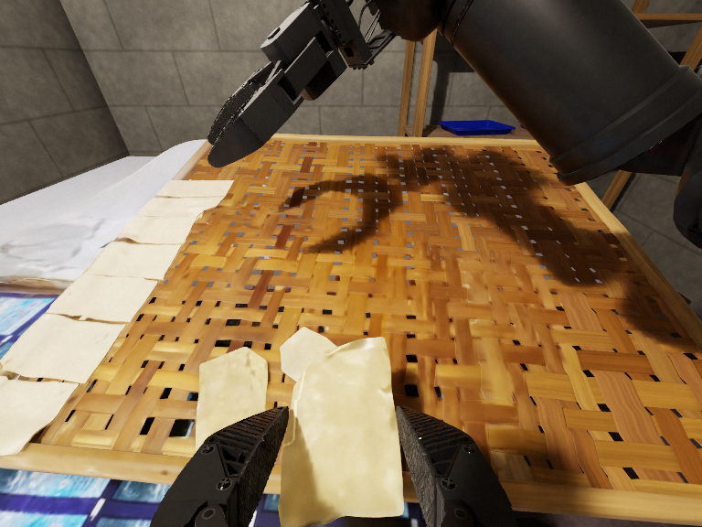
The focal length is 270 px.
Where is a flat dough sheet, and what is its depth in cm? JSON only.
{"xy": [328, 419], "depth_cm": 17.0}
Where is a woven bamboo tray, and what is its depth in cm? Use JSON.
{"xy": [501, 392], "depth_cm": 27.0}
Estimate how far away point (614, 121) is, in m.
0.17
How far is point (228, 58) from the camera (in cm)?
144.5
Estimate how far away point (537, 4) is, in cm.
16.2
